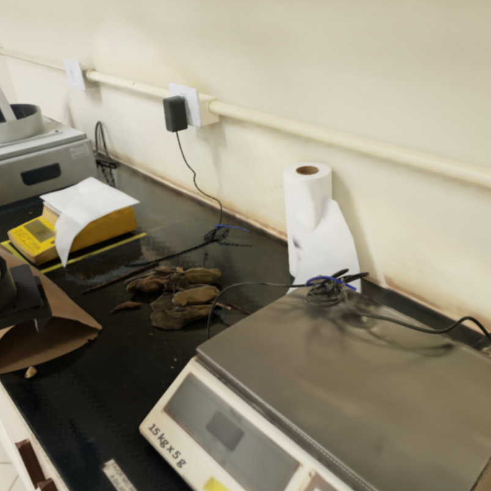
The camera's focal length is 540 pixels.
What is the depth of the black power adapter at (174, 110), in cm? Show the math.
True size ≈ 6.8 cm
Edge pixels: (172, 96), (177, 131)
Apparent size = √((177 - 172)² + (131 - 96)²) = 35 px
Distance = focal length · true size / apparent size = 540 · 6.8 / 35 = 104.9 cm
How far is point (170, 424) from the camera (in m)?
0.64
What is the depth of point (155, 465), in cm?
63.7
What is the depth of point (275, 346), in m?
0.66
